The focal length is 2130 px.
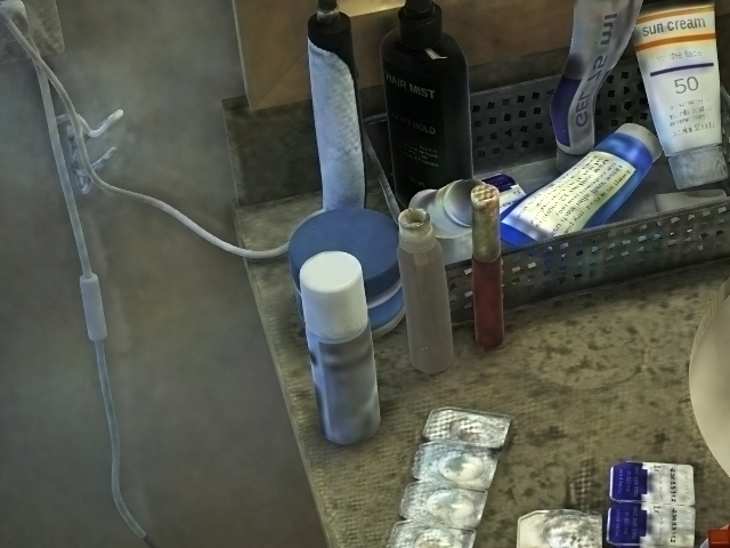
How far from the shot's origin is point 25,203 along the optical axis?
137.0 centimetres

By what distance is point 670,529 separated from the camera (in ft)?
3.715

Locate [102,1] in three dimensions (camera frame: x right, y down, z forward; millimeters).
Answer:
(-159, -164, 1287)

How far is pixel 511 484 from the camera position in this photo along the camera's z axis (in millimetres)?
1194

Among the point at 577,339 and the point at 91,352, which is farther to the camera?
the point at 91,352

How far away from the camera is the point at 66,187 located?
4.350 ft

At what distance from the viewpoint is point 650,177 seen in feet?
4.531

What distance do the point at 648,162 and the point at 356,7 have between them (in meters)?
0.210

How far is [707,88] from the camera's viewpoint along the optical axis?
52.58 inches

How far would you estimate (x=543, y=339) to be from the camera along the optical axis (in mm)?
1280

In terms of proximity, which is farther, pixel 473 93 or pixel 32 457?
pixel 32 457

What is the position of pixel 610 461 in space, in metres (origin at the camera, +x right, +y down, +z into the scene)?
(0.139, 0.106, 1.201)

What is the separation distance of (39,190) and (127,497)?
294mm

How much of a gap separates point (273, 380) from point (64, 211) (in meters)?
0.223

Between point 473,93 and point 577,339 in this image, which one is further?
point 473,93

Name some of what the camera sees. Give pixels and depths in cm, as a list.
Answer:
- white tube (692,99): 133.2 cm
- black bottle (440,98): 129.3 cm
- small cosmetic bottle (431,354): 125.3 cm
- white purple blister strip (657,523): 113.5 cm
- electric toothbrush (335,170): 130.4 cm

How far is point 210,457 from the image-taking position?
1.555m

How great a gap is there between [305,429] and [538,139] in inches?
11.48
